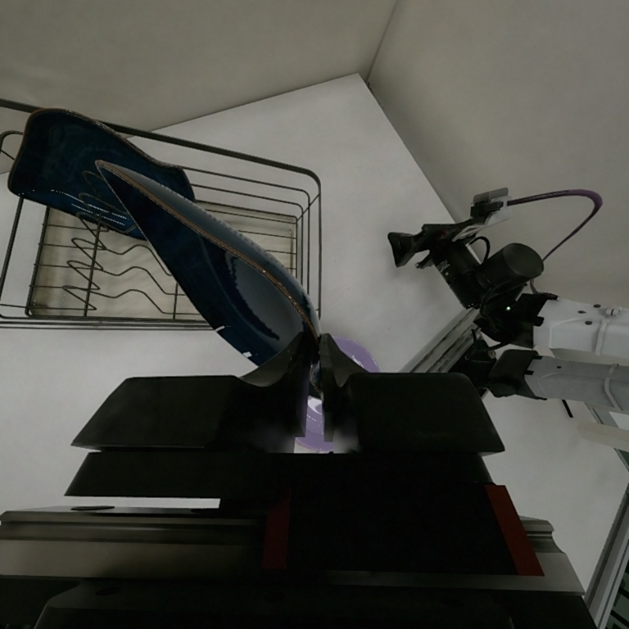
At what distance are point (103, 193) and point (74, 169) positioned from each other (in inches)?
1.34

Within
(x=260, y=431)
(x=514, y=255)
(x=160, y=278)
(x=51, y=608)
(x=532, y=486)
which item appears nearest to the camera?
(x=51, y=608)

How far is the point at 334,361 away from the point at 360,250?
452 millimetres

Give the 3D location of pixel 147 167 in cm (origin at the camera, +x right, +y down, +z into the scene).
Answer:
(-22.4, -19.7, 27.8)

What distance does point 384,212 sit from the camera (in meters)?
0.533

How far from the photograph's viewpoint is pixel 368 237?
0.509 m

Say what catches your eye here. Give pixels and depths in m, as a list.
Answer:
- dark plate [190, 246]: 0.172 m

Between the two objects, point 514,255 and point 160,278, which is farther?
point 160,278

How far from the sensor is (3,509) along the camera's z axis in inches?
11.21

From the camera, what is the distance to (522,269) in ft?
0.913

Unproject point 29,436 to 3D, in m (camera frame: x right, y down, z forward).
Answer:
(-0.412, 0.176, 0.302)

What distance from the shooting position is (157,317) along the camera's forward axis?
358 millimetres

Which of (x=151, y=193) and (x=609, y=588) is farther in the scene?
(x=609, y=588)

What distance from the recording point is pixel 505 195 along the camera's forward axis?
0.306 meters

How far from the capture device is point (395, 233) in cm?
42.6

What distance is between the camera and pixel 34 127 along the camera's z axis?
0.721 feet

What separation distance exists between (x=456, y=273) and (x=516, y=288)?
82 millimetres

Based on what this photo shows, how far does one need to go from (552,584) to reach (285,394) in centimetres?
6.7
